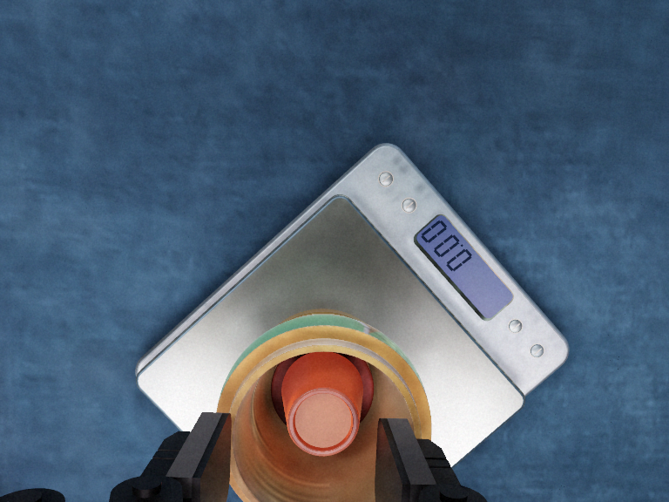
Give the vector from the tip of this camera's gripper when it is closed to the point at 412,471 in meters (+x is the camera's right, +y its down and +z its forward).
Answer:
(0.023, -0.007, -0.026)

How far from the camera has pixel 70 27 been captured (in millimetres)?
211

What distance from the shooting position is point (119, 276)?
0.726 feet

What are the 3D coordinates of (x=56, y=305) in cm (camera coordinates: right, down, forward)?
(-10.1, 2.0, 22.2)

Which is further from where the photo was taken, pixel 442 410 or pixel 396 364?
pixel 442 410

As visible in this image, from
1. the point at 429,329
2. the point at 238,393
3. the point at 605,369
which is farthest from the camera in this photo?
the point at 605,369

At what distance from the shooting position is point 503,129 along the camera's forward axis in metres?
0.219

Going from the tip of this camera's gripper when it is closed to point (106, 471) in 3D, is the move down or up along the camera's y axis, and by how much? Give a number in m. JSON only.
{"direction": "down", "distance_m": 0.032}

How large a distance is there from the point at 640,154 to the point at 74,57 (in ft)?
0.672

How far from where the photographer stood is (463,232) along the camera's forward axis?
0.213 metres

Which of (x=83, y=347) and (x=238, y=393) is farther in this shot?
(x=83, y=347)

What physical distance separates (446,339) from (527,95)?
9.2cm

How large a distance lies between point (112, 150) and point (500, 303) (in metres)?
0.148

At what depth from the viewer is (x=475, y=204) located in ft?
0.728

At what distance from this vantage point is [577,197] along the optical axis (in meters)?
0.222

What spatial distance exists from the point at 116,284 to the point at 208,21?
0.326 feet

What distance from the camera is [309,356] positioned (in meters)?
0.192

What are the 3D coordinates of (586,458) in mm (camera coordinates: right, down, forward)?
(97, 80, 234)

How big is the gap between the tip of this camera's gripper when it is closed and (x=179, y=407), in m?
0.077

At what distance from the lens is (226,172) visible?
21.8cm

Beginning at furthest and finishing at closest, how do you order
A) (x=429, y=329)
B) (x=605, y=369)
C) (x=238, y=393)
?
(x=605, y=369), (x=429, y=329), (x=238, y=393)

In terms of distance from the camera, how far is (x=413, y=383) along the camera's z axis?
16.2 cm

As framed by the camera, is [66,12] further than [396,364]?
Yes

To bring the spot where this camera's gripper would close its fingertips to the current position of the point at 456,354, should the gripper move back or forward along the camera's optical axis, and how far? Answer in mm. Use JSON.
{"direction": "forward", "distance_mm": 63}

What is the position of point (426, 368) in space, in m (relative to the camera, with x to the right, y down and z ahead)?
(0.032, 0.040, 0.210)

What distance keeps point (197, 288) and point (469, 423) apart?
10.8 centimetres

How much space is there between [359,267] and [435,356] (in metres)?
0.041
